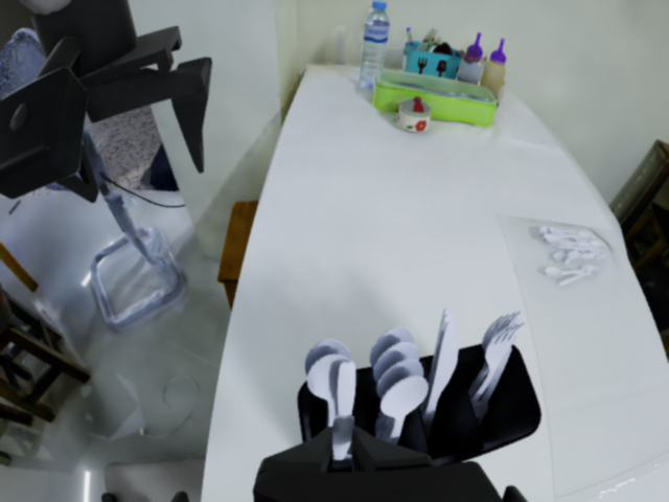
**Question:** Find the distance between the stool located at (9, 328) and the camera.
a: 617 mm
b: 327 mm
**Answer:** a

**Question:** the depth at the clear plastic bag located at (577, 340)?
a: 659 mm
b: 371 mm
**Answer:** b

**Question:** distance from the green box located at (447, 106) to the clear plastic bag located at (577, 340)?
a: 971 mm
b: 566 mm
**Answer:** b

